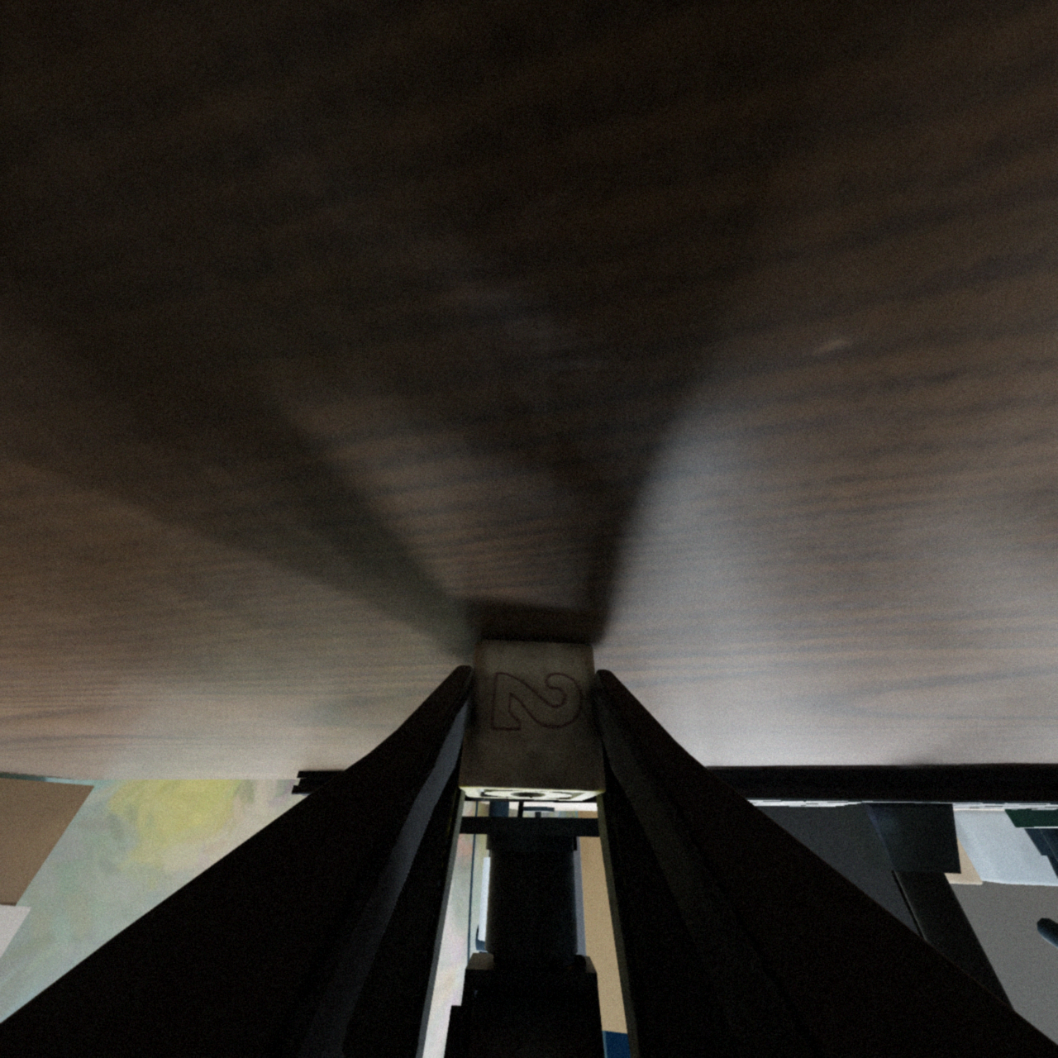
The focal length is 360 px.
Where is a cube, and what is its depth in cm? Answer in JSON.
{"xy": [540, 755], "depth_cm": 7.5}
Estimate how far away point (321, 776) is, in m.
0.32
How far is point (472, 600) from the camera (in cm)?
7.6
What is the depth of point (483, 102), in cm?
2.4
